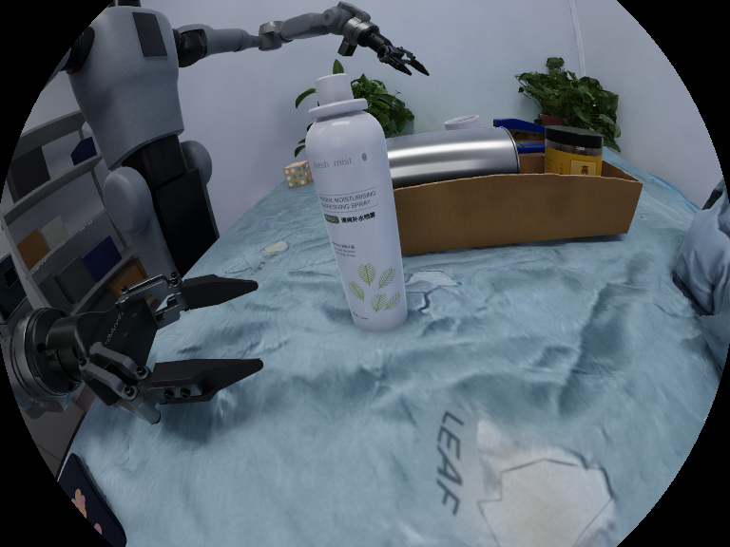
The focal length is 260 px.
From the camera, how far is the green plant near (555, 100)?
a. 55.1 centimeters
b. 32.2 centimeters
a.
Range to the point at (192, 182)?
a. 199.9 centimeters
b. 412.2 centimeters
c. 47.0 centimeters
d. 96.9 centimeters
c.
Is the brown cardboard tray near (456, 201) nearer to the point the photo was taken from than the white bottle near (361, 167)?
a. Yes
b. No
b.
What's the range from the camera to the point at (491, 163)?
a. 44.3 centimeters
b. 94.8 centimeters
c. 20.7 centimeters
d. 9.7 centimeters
c.
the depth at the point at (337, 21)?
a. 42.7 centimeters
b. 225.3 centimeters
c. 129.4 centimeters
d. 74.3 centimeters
a.
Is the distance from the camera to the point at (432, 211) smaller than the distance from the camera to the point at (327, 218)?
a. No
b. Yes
a.
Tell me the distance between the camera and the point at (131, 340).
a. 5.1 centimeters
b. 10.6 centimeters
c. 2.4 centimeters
b.
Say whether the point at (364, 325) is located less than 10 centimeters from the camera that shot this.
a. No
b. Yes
a.
